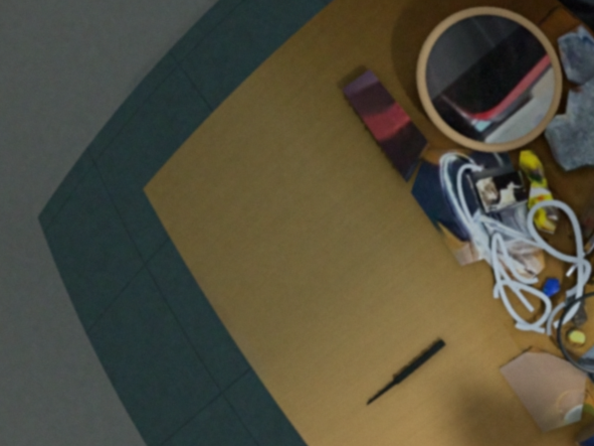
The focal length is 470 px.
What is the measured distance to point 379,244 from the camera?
52.4 cm

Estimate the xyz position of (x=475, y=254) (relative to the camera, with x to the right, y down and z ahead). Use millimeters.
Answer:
(189, 32, 473)

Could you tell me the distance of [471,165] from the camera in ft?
1.595

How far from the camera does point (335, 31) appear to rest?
590 mm

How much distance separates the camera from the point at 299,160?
1.911ft

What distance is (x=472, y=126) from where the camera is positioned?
47.4 centimetres

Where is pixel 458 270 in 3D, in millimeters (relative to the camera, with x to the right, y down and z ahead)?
(173, 50, 482)

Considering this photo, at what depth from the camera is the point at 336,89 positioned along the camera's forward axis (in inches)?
22.67

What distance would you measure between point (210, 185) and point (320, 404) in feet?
1.042

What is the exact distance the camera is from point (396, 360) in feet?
1.628

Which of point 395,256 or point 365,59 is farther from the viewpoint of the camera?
point 365,59

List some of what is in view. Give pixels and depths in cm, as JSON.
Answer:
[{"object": "dark blue flat slab", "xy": [431, 182], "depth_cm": 50.5}, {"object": "tan card sheet", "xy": [543, 373], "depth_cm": 42.3}, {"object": "round table mirror", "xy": [510, 60], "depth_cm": 45.2}]

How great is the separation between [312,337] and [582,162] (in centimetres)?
36.3

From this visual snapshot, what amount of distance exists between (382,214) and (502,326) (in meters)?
0.182

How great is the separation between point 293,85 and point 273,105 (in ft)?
0.122

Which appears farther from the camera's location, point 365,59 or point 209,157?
point 209,157

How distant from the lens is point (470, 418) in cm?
45.1

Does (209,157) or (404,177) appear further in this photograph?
(209,157)
